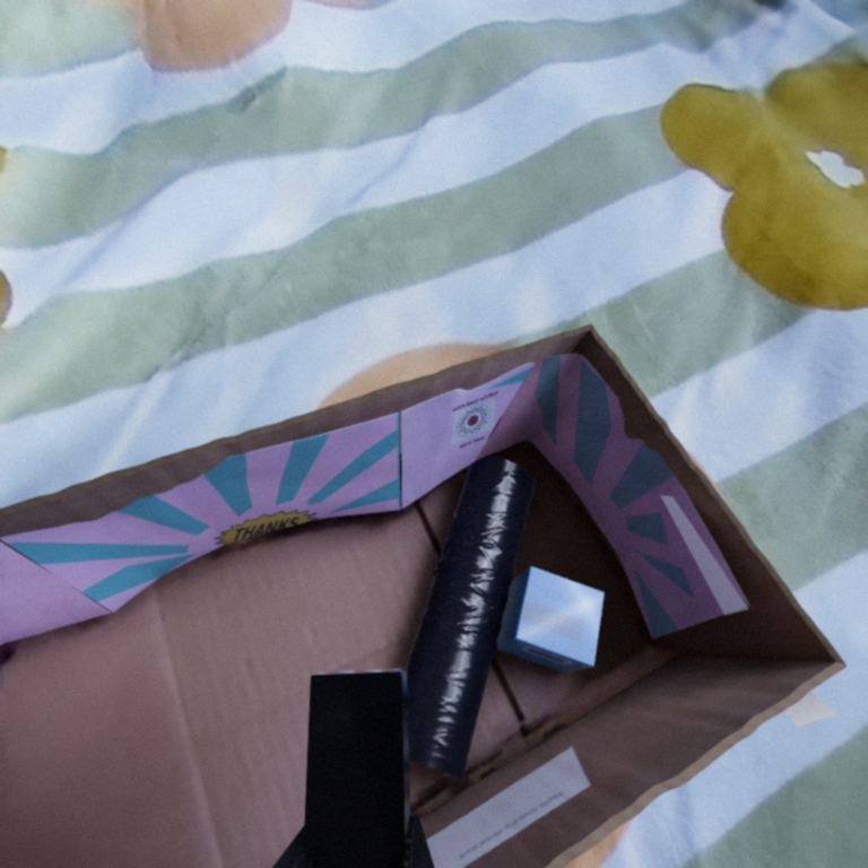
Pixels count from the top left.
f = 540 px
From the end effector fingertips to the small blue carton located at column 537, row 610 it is 138 millimeters.
